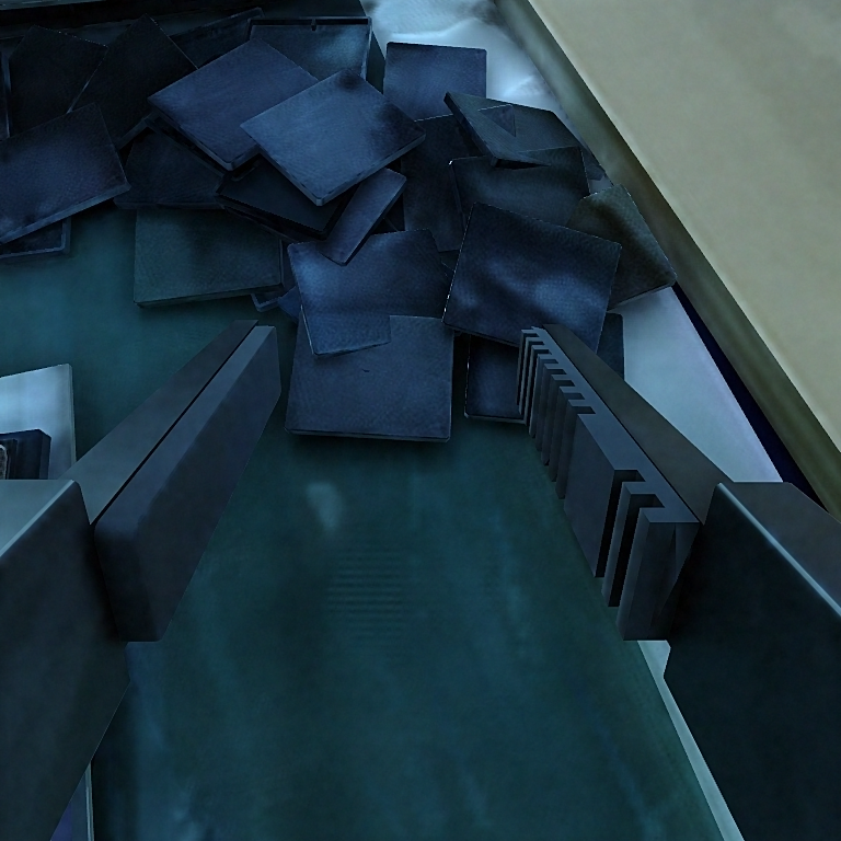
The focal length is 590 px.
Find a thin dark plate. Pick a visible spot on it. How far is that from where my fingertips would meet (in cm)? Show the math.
Where the fingertips would meet: pixel (400, 361), depth ~ 9.5 cm
Thin dark plate: pixel (412, 399), depth ~ 11.2 cm
Forward = object depth - fingertip depth = 11.2 - 9.5 = 1.7 cm
Right of the fingertips ~ 0.2 cm
Down from the fingertips ~ 0.6 cm
Total distance = sqrt(forward**2 + right**2 + down**2) = sqrt(1.7**2 + 0.2**2 + 0.6**2) = 1.8 cm
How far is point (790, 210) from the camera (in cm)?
12.3
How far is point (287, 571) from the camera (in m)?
0.105
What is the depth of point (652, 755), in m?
0.095
